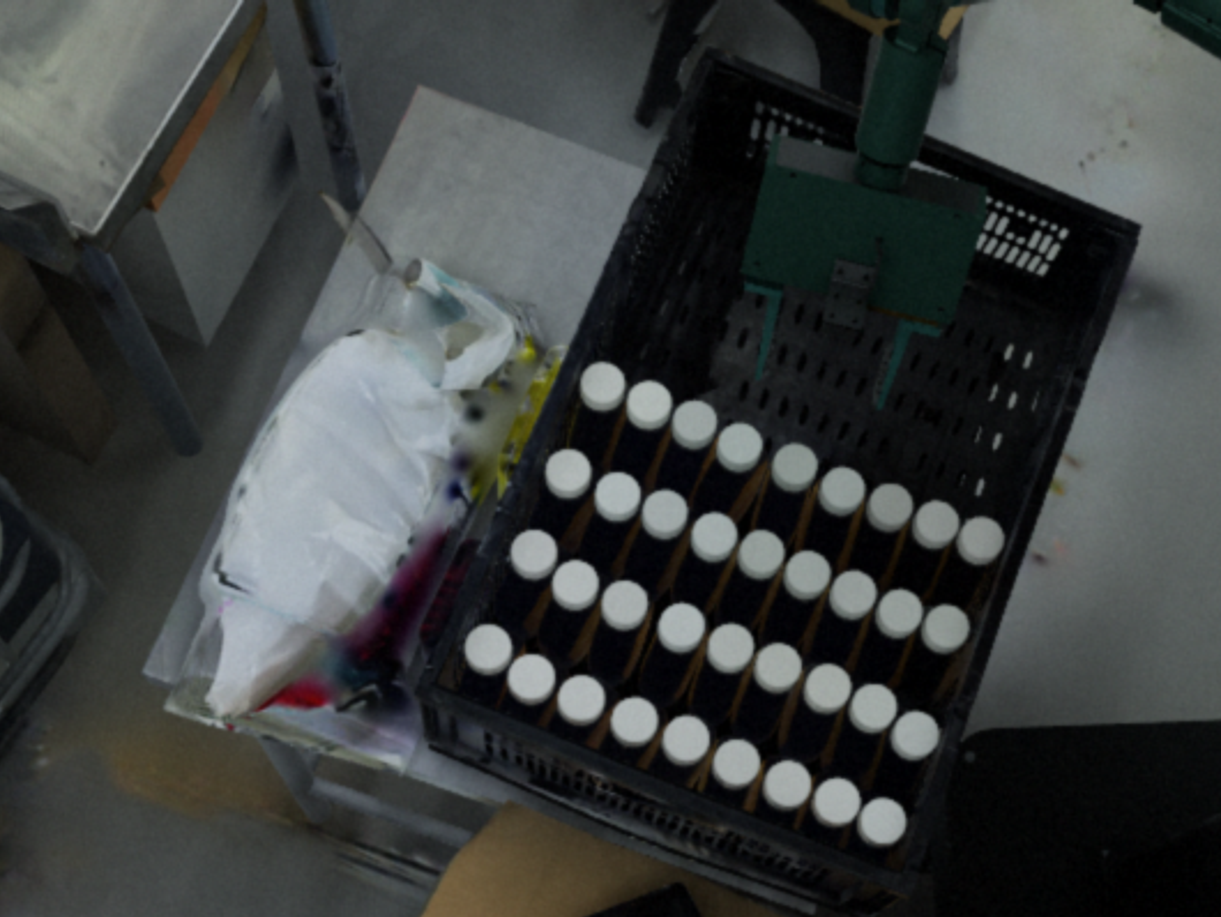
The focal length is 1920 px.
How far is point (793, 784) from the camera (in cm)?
151.4
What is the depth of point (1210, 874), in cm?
189.2
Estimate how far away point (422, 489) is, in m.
1.617
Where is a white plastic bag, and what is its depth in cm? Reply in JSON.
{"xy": [360, 533], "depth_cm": 158.8}
